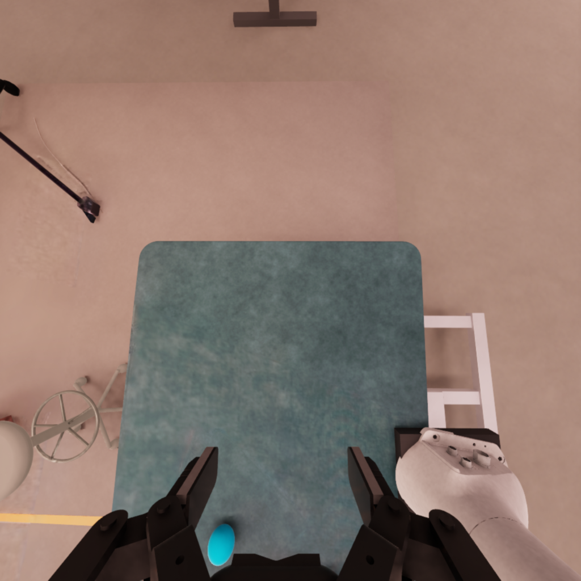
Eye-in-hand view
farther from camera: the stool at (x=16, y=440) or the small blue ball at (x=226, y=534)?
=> stool
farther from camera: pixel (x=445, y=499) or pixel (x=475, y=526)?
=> pixel (x=445, y=499)
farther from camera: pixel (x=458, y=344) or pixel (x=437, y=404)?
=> pixel (x=458, y=344)
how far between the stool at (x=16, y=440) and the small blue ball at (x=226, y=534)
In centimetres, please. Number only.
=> 86.4
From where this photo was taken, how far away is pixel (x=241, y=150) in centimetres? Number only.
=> 131.3
